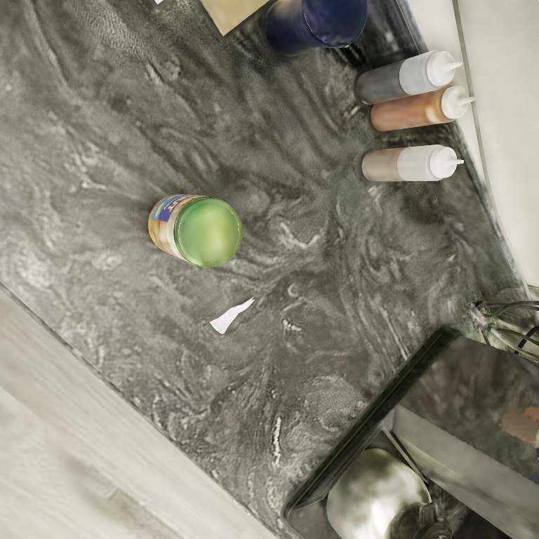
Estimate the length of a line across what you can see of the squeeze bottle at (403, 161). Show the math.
True span: about 4.8 cm
Opposite edges: (403, 147), (403, 180)
Apparent span = 180 - 147 = 33 px
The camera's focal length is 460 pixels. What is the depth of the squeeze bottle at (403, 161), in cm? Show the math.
Depth = focal length * true span / apparent span = 460 * 4.8 / 33 = 66.9 cm
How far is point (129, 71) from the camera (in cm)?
55.8
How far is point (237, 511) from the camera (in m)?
1.811
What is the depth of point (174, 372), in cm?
64.8
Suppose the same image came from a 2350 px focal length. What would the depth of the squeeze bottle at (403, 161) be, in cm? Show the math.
Depth = focal length * true span / apparent span = 2350 * 4.8 / 33 = 341.8 cm
